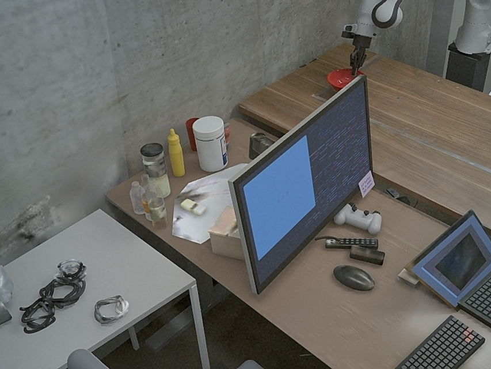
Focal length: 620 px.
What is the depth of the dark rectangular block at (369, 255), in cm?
189.4
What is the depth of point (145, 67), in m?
2.215
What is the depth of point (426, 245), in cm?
201.6
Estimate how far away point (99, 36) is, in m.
2.022
